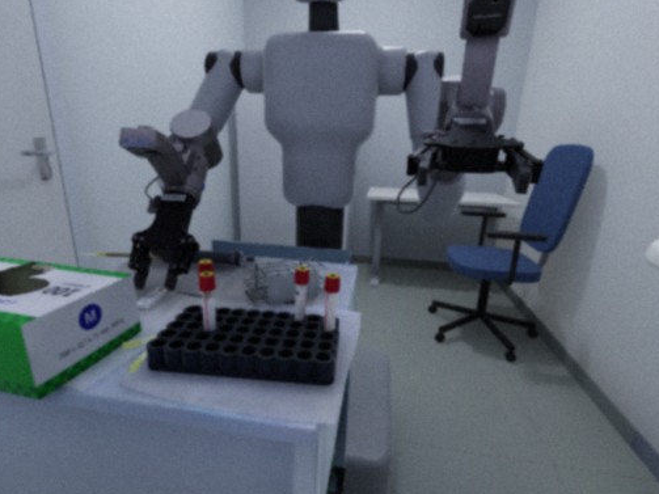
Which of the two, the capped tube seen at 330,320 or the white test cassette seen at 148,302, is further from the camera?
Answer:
white test cassette
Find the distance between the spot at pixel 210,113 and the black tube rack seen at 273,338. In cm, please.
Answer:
66.9
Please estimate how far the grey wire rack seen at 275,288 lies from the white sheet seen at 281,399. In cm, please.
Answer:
18.5
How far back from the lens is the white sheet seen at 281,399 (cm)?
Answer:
30.2
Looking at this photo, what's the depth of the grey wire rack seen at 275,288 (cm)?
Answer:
46.7
